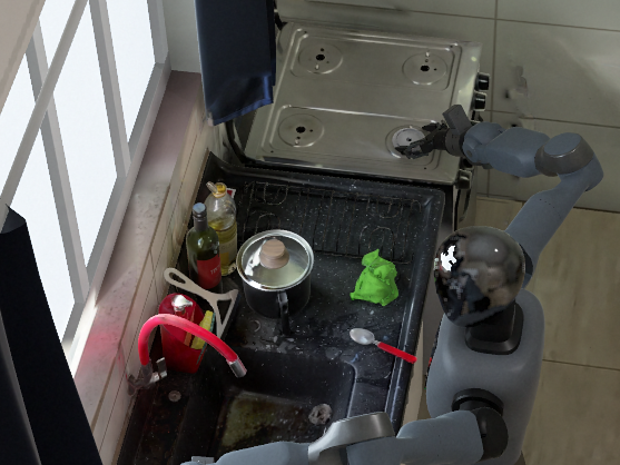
the dark blue hanging cloth at (11,333) vs the glass pot lid at (272,258) farther: the glass pot lid
depth at the red flexible tap at (163,319): 409 centimetres
Euclidean the black milk pot at (295,298)–the dark green wine bottle at (206,259): 22 centimetres
the spot at (148,368) z-depth: 425 centimetres
depth at the spot at (292,145): 493 centimetres
camera-to-black milk pot at (295,298) distance: 454 centimetres
estimated depth of the dark green wine bottle at (206,259): 449 centimetres
camera depth of the spot at (302,411): 454 centimetres
